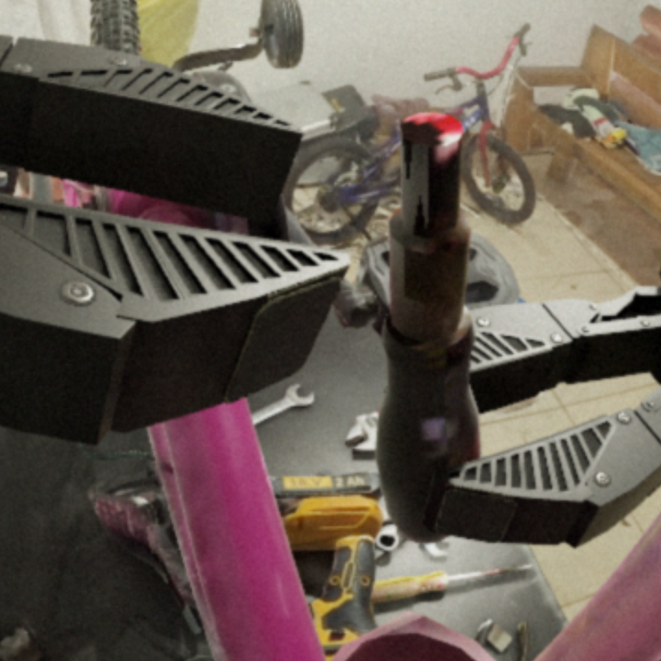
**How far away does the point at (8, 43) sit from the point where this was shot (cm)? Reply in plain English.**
From the lens, the point at (8, 43) is about 14.5 cm away.

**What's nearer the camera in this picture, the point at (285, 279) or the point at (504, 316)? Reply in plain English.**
Of the point at (285, 279) and the point at (504, 316), nearest the camera position is the point at (285, 279).

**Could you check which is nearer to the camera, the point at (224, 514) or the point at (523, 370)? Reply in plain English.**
Of the point at (523, 370) and the point at (224, 514), the one nearer the lens is the point at (523, 370).

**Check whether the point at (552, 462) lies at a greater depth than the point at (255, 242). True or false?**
true

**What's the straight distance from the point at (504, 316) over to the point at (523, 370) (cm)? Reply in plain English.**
The Euclidean distance from the point at (504, 316) to the point at (523, 370) measures 2.3 cm.

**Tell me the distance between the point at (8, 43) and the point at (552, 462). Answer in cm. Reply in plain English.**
The real-world distance between the point at (8, 43) and the point at (552, 462) is approximately 19.2 cm.

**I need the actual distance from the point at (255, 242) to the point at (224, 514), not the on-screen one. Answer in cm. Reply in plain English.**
From the point at (255, 242) to the point at (224, 514) it is 21.9 cm.

